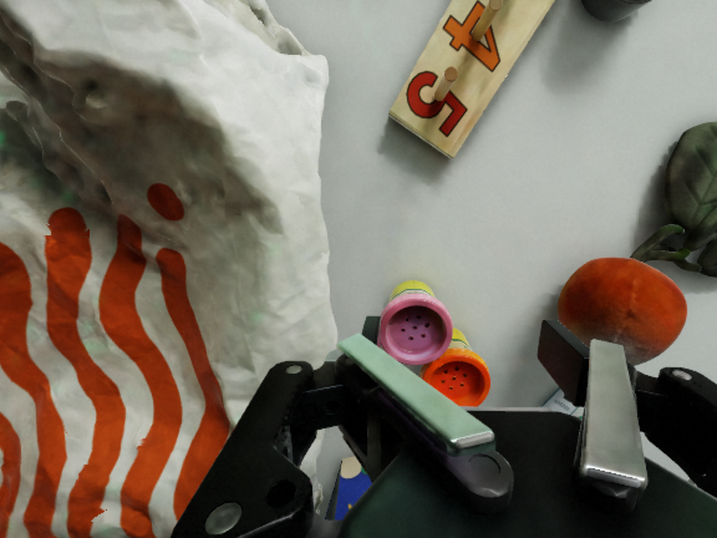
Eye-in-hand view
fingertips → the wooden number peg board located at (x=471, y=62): 166 millimeters.
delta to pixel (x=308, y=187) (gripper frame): 77 millimeters left, then 69 millimeters up, then 20 millimeters forward.
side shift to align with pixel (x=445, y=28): 1 millimeter left.
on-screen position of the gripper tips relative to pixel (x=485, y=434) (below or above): Above.
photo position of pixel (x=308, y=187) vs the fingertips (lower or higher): Higher.
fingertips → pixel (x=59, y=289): 249 millimeters.
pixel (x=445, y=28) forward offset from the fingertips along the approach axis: 80 millimeters.
